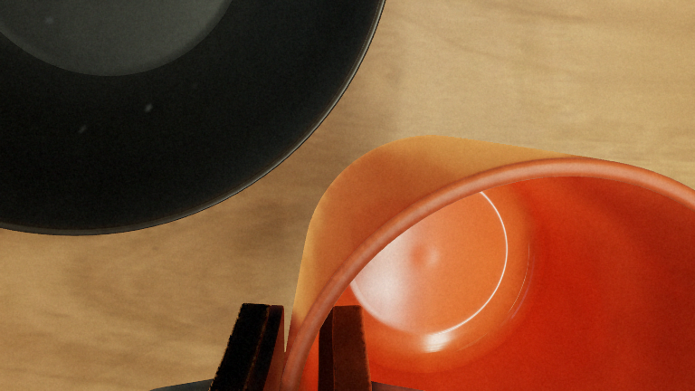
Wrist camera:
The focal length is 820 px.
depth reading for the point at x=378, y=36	29 cm
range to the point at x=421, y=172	13 cm
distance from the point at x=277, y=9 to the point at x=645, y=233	16 cm
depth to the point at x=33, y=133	26 cm
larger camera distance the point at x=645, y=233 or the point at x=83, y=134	The point at x=83, y=134
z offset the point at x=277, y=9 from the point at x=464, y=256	7 cm
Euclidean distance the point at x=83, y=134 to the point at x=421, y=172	17 cm
